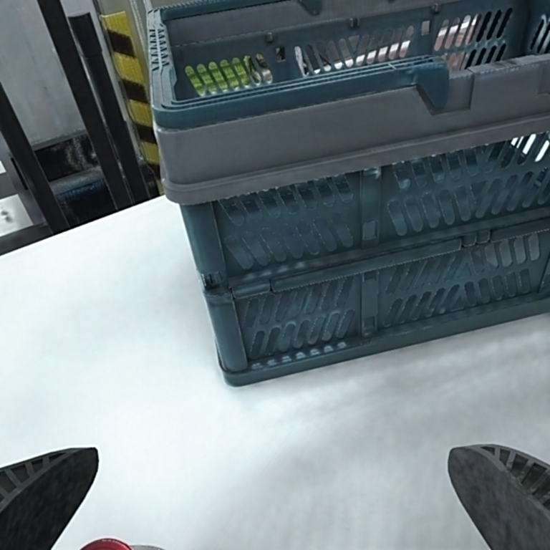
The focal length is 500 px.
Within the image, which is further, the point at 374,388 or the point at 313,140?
the point at 374,388

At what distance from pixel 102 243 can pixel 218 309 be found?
12.67 inches

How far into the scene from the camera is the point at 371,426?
394mm

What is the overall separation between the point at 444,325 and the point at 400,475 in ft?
0.466

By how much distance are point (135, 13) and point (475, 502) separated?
204.2 centimetres

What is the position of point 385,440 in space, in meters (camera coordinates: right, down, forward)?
(0.085, 0.127, 0.383)

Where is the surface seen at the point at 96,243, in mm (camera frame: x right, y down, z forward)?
(-229, -40, 637)

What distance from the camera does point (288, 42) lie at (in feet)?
1.775

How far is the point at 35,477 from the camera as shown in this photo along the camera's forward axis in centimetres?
11.1

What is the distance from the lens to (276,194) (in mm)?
333

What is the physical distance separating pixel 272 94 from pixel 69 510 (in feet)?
0.762

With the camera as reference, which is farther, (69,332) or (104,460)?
(69,332)

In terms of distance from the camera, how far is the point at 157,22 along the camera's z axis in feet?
1.506

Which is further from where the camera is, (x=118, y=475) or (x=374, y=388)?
(x=374, y=388)

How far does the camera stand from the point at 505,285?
440 mm

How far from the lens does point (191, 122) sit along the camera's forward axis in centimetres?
28.2

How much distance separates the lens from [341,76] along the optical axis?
29.0 cm
